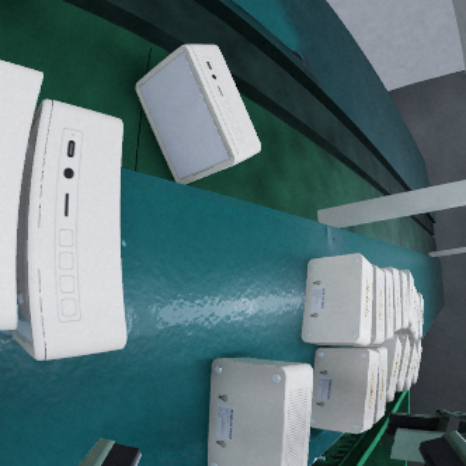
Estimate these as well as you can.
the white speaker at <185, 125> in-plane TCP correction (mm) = left: 89, up: 157
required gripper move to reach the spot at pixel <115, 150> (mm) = left: 91, up: 105, forward: 97
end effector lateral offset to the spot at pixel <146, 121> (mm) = left: 144
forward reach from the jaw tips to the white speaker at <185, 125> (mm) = 256
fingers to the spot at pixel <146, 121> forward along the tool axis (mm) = 280
